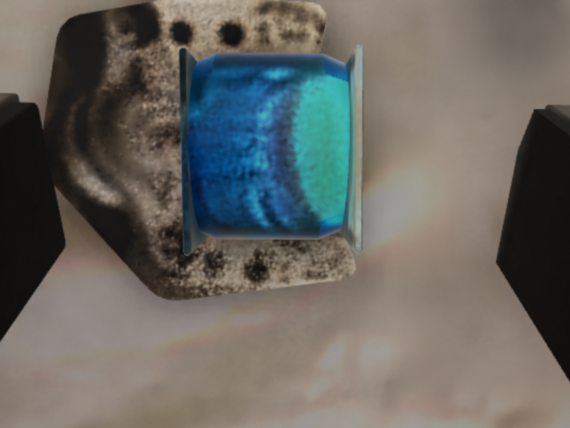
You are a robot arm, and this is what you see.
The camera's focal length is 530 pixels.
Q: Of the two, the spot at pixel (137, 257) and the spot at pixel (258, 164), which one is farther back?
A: Farther: the spot at pixel (137, 257)
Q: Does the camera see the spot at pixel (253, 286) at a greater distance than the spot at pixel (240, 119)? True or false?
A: true
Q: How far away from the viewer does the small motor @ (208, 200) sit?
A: Approximately 8.8 centimeters.
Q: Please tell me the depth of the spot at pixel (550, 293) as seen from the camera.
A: I'd estimate 6.5 centimeters.
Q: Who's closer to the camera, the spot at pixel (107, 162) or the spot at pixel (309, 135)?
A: The spot at pixel (309, 135), by the look of it.
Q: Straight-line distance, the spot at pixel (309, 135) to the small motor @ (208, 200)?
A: approx 2.0 centimeters
